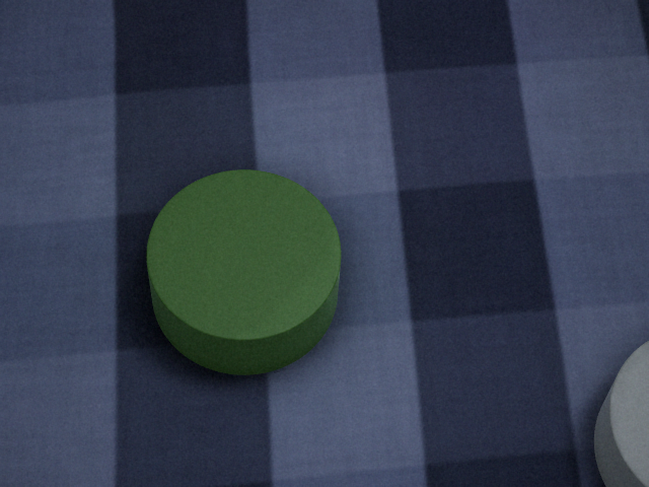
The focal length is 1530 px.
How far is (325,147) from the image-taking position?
1.416ft

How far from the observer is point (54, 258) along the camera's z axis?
412 millimetres

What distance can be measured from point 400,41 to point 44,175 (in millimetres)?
111

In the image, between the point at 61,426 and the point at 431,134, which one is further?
the point at 431,134

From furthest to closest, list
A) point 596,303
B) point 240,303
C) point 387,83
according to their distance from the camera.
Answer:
point 387,83, point 596,303, point 240,303

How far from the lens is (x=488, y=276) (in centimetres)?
41.3

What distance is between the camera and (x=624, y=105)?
442 millimetres

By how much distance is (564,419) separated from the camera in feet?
1.291

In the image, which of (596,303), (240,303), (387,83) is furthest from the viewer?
(387,83)

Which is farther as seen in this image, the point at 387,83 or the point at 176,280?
the point at 387,83

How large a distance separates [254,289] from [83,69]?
9.9 centimetres

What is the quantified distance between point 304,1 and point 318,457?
0.144 m

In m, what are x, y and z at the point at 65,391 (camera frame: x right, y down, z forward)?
(-0.067, 0.038, 0.393)

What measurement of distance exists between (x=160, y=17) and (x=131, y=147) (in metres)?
0.046

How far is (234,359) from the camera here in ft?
1.273

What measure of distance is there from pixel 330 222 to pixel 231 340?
42 millimetres

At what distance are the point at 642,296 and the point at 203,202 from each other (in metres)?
0.120

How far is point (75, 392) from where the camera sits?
0.393 metres

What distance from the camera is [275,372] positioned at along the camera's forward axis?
1.304ft

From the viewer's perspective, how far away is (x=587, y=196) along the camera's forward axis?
0.426m

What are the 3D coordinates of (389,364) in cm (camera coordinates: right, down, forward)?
(1.7, 3.2, 39.9)

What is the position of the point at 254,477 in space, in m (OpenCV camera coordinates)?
(-0.018, 0.059, 0.383)
